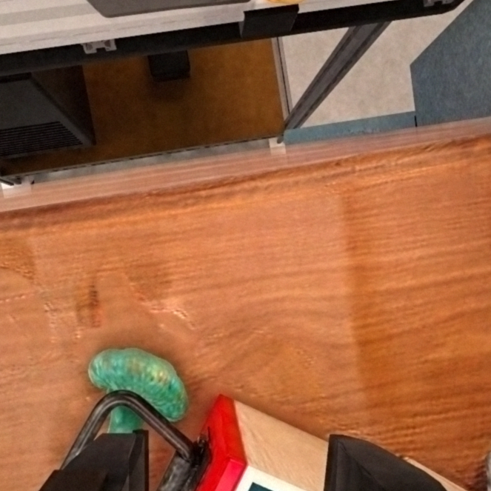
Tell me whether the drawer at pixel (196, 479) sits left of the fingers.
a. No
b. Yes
b.
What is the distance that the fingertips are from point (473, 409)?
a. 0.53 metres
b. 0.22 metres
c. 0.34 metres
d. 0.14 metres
b.
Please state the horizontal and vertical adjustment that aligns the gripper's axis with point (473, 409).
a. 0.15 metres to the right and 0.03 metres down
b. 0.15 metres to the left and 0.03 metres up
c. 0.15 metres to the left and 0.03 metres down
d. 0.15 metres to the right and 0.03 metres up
a.
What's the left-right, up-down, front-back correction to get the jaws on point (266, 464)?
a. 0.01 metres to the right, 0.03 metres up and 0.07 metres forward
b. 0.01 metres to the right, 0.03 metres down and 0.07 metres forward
b.
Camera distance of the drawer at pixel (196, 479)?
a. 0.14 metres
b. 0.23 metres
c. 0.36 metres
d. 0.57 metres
b.
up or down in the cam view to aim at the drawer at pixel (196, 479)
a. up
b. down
b.
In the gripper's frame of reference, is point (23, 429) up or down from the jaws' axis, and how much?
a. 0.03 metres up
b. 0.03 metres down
b.
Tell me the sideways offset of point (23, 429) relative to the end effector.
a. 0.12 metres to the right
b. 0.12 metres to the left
b.
